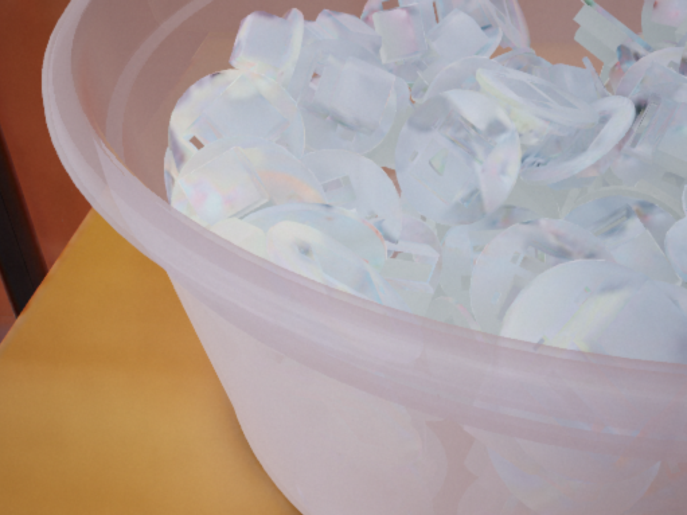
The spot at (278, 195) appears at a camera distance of 7.5 inches.
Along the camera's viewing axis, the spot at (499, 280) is 7.4 inches out.
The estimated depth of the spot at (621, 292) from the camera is 4.7 inches.
